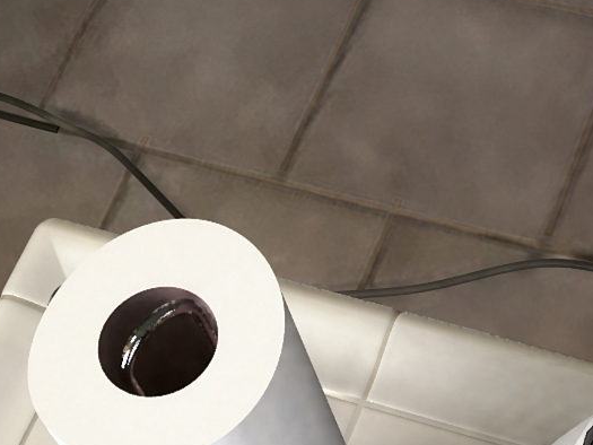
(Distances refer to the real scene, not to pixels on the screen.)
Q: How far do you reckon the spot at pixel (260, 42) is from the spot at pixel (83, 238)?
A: approx. 1.25 m
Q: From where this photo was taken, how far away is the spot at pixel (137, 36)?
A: approx. 2.32 m
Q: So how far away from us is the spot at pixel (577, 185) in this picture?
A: approx. 2.10 m
